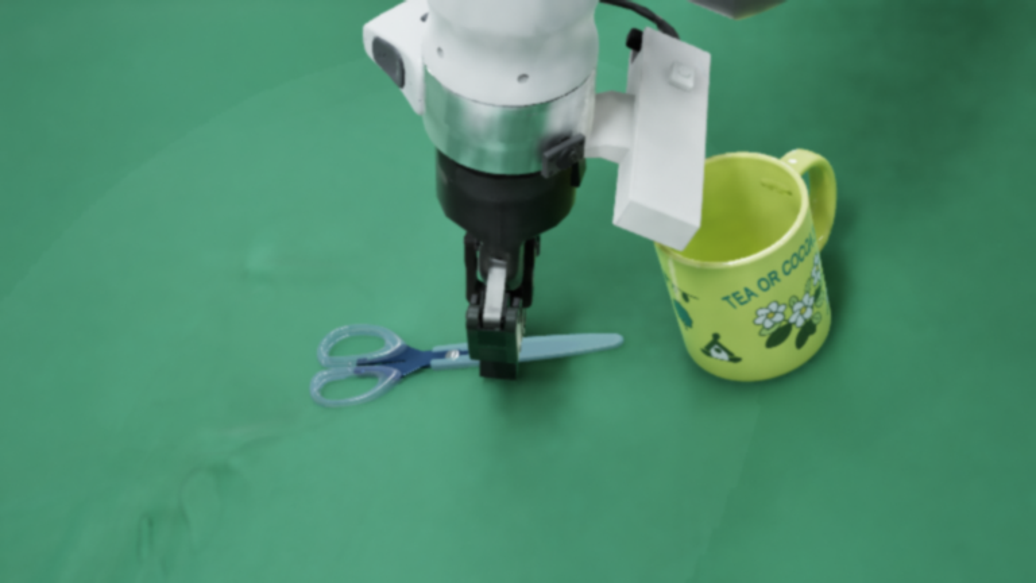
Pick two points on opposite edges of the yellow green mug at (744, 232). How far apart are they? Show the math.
True size ≈ 12.5 cm
Edges: (744, 152), (744, 381)
Size in pixels = 381 - 152 = 229 px
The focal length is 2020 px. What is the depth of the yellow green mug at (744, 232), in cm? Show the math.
Depth = focal length · true size / size in pixels = 2020 · 12.5 / 229 = 110.3 cm
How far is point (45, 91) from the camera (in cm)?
147.1
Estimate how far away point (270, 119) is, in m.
1.38
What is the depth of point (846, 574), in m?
1.01
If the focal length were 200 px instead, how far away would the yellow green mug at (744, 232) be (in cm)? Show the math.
Depth = focal length · true size / size in pixels = 200 · 12.5 / 229 = 10.9 cm
